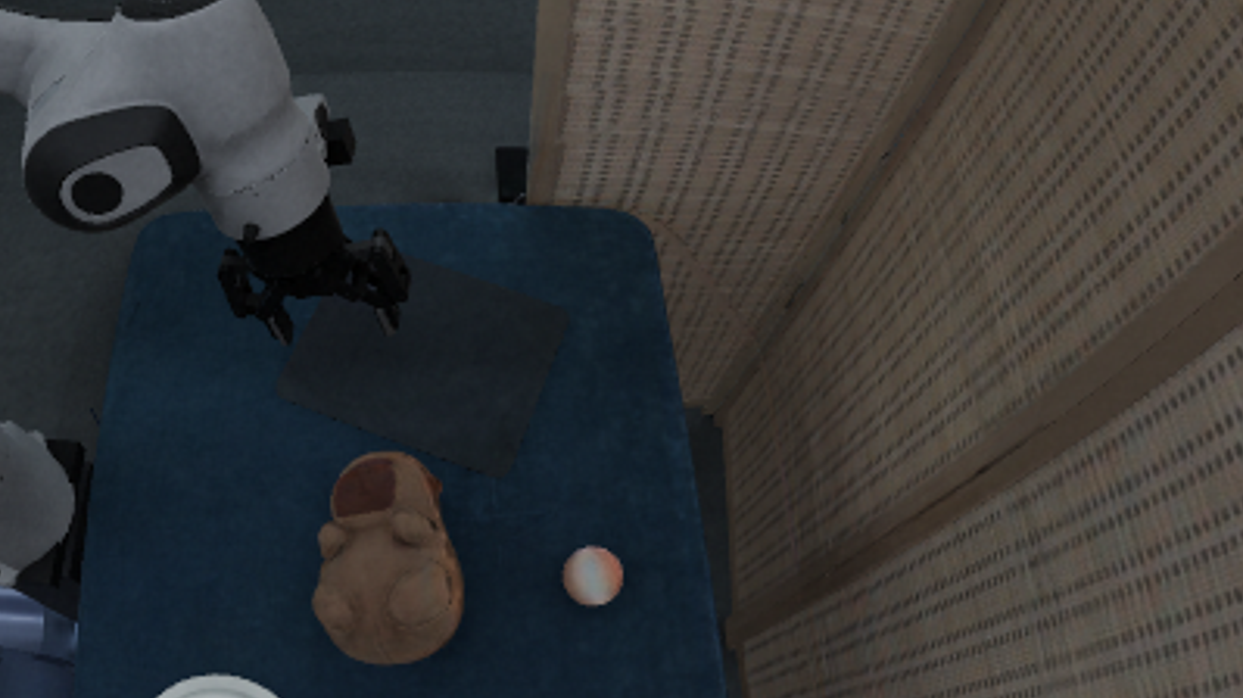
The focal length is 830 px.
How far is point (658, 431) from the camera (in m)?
0.96
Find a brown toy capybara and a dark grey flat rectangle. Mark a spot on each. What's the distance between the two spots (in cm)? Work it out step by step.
Brown toy capybara: at (378, 553), depth ≈ 74.7 cm
Dark grey flat rectangle: at (338, 369), depth ≈ 95.8 cm
Offset across the image ≈ 19.8 cm
Depth offset = 95.8 − 74.7 = 21.1 cm
Distance = √(offset across the image² + depth offset²) = √(19.8² + 21.1²) = 28.9 cm
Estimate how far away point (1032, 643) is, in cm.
70.6
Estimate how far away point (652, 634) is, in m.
0.86
